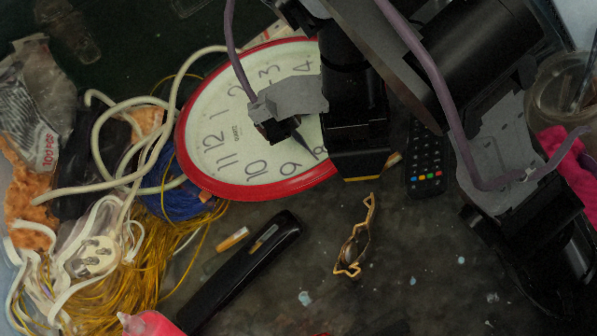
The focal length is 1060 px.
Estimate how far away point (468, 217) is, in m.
0.913
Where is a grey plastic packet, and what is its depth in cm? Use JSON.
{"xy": [23, 71], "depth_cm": 132.2}
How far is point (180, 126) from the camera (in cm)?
131.3
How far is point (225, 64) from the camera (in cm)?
136.3
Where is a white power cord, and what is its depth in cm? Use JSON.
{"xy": [93, 253], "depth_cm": 125.5}
